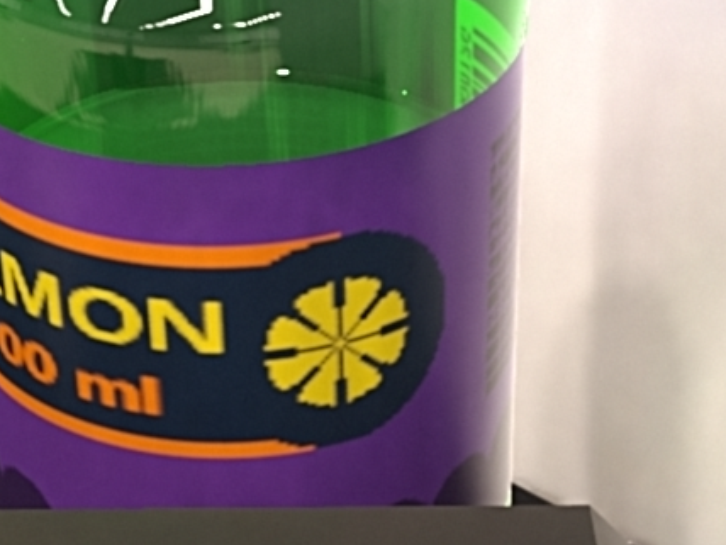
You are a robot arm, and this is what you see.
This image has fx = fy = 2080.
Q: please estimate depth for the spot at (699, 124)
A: 33.0 cm
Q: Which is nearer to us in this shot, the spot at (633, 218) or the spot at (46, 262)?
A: the spot at (46, 262)
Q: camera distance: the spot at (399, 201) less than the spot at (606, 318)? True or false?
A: true
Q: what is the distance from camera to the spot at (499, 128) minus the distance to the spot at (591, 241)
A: -15.1 cm
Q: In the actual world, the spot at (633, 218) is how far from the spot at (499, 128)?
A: 14.5 cm
